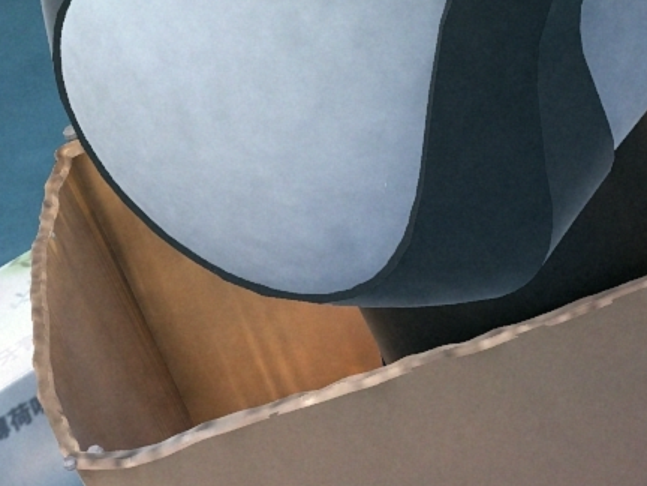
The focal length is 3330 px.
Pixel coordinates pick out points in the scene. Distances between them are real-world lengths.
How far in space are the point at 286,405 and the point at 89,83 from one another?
171 millimetres

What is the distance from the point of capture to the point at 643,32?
514mm

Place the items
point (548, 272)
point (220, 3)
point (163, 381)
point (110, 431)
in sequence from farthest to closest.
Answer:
1. point (163, 381)
2. point (110, 431)
3. point (548, 272)
4. point (220, 3)

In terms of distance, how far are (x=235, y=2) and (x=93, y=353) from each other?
279 millimetres

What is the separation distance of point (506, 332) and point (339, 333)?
149mm

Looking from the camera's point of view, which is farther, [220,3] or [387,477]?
[387,477]

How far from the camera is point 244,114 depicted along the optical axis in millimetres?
497

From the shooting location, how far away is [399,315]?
2.262 ft

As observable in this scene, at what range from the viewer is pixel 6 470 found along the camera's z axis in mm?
936

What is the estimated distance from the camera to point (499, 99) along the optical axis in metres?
0.484

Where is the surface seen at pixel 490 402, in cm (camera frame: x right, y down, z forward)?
(3.4, 3.3, 68.2)

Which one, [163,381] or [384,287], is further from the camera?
[163,381]

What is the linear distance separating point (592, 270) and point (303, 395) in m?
0.064

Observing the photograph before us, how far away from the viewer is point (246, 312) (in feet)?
2.665

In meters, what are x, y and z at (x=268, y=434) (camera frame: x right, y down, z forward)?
(-0.011, 0.039, 0.678)

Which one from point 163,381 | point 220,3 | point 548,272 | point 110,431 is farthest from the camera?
point 163,381

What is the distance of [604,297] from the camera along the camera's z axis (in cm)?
67.2

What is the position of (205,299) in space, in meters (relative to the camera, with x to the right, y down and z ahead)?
(-0.029, 0.014, 0.809)

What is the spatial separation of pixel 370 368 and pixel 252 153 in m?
0.327

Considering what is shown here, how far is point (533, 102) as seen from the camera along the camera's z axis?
485mm

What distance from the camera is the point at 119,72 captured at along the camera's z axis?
1.669 feet

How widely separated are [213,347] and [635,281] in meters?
0.168
